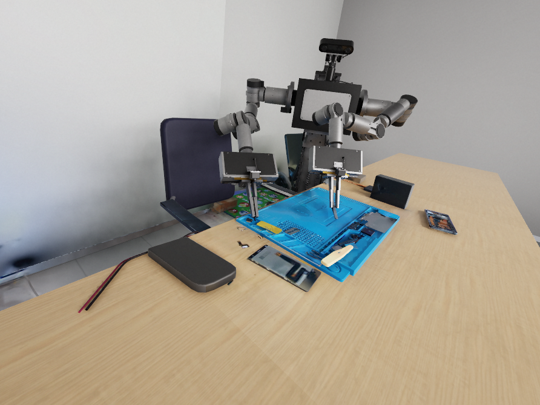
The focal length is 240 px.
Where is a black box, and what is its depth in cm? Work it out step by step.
Position in the image: (382, 192)
Edge pixels: (387, 203), (395, 178)
Size in the image = sqrt((395 - 387)^2 + (203 - 178)^2) = 26 px
True size: about 9.8 cm
Distance = focal length * true size / size in the image = 240 * 9.8 / 26 = 90.5 cm
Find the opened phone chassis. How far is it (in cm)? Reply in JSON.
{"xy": [441, 220], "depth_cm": 78.0}
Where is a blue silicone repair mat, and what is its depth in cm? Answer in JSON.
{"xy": [317, 214], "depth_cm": 72.0}
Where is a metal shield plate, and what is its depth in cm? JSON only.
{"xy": [387, 222], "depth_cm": 69.5}
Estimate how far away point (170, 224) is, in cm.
193.7
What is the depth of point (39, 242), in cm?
130.6
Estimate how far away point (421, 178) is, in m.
1.33
